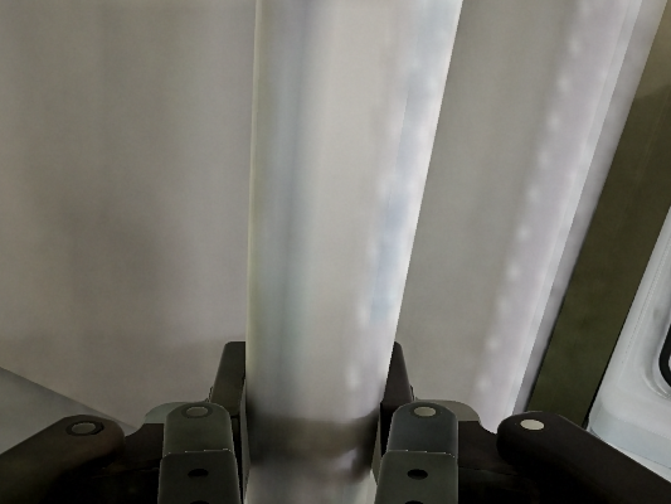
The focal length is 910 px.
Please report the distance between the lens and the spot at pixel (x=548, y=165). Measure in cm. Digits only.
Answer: 17.2
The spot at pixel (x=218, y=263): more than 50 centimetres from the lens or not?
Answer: no
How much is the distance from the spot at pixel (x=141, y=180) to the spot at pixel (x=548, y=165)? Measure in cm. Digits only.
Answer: 10.4
